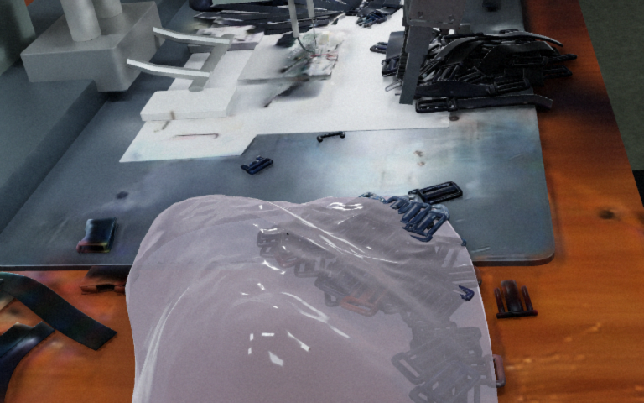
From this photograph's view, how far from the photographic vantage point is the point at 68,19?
93.6cm

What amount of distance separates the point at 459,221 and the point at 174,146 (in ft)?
1.074

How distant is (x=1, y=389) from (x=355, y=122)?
42.7cm

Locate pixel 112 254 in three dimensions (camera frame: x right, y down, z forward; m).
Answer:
(-0.179, 0.046, 0.699)

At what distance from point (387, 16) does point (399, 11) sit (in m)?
0.021

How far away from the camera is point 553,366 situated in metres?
0.534

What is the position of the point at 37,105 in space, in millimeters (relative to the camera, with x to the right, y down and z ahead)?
(-315, -106, 901)

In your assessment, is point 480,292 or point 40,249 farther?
point 40,249

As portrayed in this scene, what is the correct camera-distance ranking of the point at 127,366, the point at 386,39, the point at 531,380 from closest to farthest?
the point at 531,380
the point at 127,366
the point at 386,39

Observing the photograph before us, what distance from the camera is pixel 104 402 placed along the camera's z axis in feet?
1.840

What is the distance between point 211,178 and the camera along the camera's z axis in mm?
785

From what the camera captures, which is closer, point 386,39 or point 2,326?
point 2,326

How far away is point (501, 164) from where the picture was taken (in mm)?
737

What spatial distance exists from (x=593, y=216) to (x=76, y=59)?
596mm

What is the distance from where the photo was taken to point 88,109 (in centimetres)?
92.9

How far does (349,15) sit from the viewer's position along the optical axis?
1089mm

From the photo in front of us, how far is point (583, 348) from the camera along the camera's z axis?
54.3 cm

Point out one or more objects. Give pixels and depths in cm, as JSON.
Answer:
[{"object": "black strap", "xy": [38, 291], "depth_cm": 67.3}, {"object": "dark plastic buckle", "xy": [450, 185], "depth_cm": 71.2}, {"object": "pronged buckle", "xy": [517, 309], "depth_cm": 57.6}, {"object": "sewing machine", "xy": [60, 39], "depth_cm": 96.5}]
